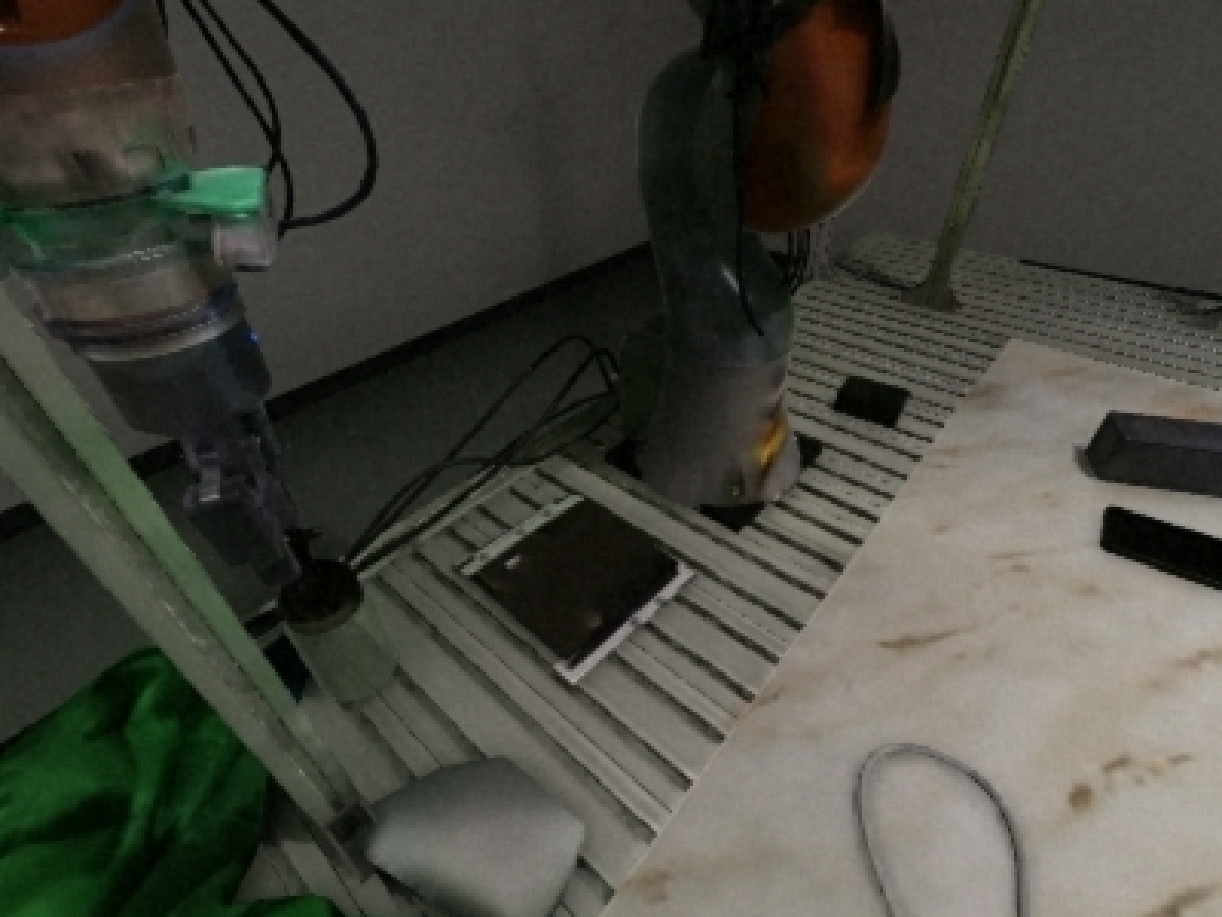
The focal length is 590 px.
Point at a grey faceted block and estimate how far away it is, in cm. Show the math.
Location: (517, 869)
Edge pixels: (403, 785), (564, 893)
Size in pixels = √((564 - 403)² + (893 - 785)²) = 194 px
Real size ≈ 13.4 cm
Depth = focal length · real size / size in pixels = 590 · 13.4 / 194 = 40.8 cm
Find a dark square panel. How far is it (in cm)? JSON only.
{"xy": [591, 563], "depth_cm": 58.3}
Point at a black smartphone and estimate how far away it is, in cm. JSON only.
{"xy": [1208, 570], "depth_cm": 54.8}
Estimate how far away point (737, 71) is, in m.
0.393
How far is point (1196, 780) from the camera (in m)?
0.416
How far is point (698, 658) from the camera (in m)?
0.524
